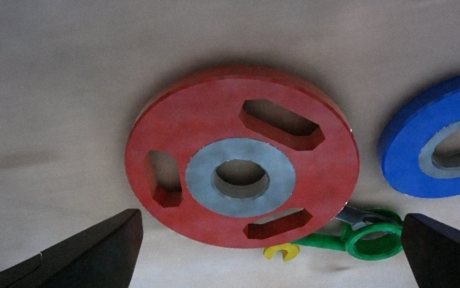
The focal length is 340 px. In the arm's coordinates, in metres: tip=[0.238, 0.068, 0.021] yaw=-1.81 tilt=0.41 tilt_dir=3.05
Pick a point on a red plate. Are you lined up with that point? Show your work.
Red plate: pixel (209, 116)
Where the gripper would land: (260, 156)
Gap right in the image ≈ -0.019 m
Gap up in the image ≈ 0.018 m
Image right, in the arm's axes = (cos(yaw), sin(yaw)) = (cos(-1.81), sin(-1.81)) = (-0.237, -0.972)
Image up, in the arm's axes = (-sin(yaw), cos(yaw)) = (0.972, -0.237)
Move = gap right × image right + gap up × image up = -0.019 × (-0.237, -0.972) + 0.018 × (0.972, -0.237) = (0.022, 0.014) m
Goal = tip + move = (0.238, 0.068) + (0.022, 0.014) = (0.260, 0.082) m
Distance to move = √(0.022² + 0.014²) = 0.026 m
Lined up (within 0.02 m)? 0.026 ≥ 0.02, so no
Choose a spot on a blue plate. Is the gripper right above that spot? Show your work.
Blue plate: pixel (409, 155)
Where the gripper would land: (260, 156)
Gap right in the image ≈ 0.063 m
Gap up in the image ≈ -0.008 m
Image right, in the arm's axes = (cos(yaw), sin(yaw)) = (cos(-1.81), sin(-1.81)) = (-0.237, -0.972)
Image up, in the arm's axes = (-sin(yaw), cos(yaw)) = (0.972, -0.237)
Move = gap right × image right + gap up × image up = 0.063 × (-0.237, -0.972) + (-0.008) × (0.972, -0.237) = (-0.023, -0.059) m
Goal = tip + move = (0.238, 0.068) + (-0.023, -0.059) = (0.215, 0.009) m
Distance to move = √((-0.023)² + (-0.059)²) = 0.063 m
Lined up (within 0.02 m)? 0.063 ≥ 0.02, so no
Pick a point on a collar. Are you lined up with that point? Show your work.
Collar: pixel (382, 217)
Where the gripper would land: (260, 156)
Gap right in the image ≈ 0.063 m
Gap up in the image ≈ -0.053 m
Image right, in the arm's axes = (cos(yaw), sin(yaw)) = (cos(-1.81), sin(-1.81)) = (-0.237, -0.972)
Image up, in the arm's axes = (-sin(yaw), cos(yaw)) = (0.972, -0.237)
Move = gap right × image right + gap up × image up = 0.063 × (-0.237, -0.972) + (-0.053) × (0.972, -0.237) = (-0.066, -0.049) m
Goal = tip + move = (0.238, 0.068) + (-0.066, -0.049) = (0.172, 0.019) m
Distance to move = √((-0.066)² + (-0.049)²) = 0.082 m
Lined up (within 0.02 m)? 0.082 ≥ 0.02, so no
